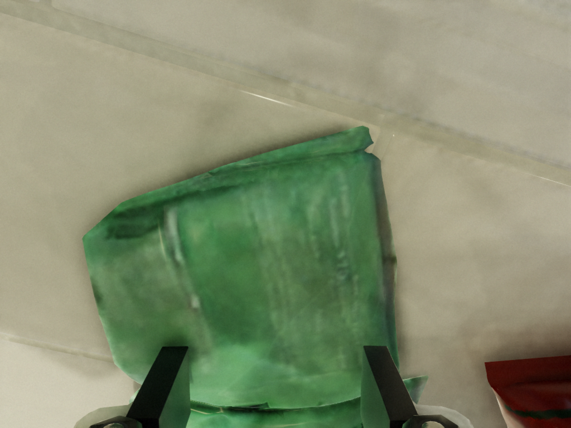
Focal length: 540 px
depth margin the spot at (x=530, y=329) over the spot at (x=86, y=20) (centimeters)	4.8
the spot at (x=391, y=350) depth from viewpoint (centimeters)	17.3
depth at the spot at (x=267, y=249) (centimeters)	14.3
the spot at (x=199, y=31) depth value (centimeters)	13.1
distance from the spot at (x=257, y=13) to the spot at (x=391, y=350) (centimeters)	10.9
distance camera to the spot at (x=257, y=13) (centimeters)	13.0
